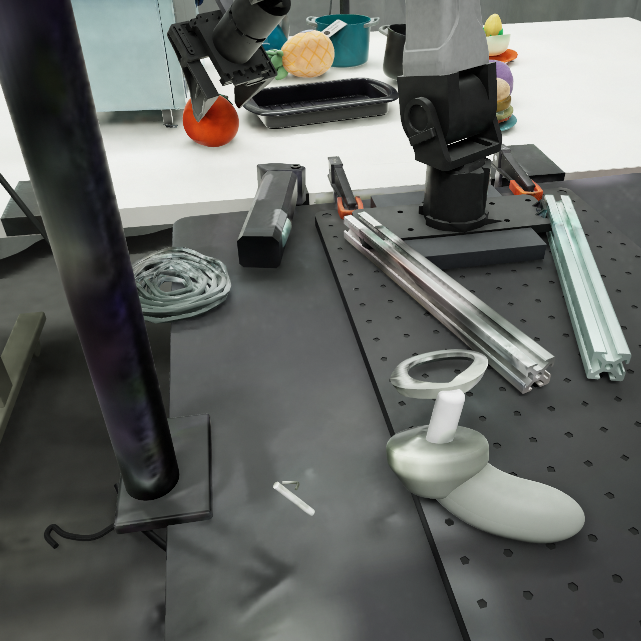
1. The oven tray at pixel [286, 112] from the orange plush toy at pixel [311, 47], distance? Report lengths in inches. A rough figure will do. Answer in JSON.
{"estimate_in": 11}
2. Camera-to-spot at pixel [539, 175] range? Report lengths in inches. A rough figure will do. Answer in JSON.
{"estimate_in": 32}
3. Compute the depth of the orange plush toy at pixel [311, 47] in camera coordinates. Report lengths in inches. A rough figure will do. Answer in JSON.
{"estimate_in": 46}
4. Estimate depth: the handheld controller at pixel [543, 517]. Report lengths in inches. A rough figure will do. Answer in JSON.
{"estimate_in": 13}
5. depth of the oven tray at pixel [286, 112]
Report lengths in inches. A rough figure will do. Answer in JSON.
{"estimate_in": 37}
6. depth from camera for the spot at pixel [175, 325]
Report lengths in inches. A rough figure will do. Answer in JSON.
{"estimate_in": 22}
